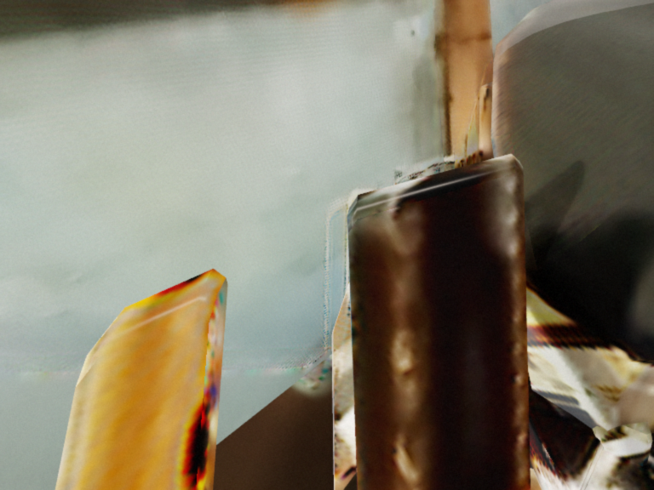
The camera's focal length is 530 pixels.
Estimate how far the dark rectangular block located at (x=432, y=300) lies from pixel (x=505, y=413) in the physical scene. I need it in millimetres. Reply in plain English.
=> About 39 millimeters apart.
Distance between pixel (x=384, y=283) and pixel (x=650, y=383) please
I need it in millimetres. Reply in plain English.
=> Approximately 110 millimeters.
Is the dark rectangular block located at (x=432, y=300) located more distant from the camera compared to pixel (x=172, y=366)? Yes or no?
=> yes
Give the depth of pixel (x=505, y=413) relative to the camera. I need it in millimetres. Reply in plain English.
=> It's about 149 millimeters away.
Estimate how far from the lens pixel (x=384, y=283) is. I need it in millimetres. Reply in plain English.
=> I'd estimate 140 millimeters.
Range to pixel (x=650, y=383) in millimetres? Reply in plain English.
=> Close to 182 millimeters.
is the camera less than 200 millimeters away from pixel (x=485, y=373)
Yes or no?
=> yes
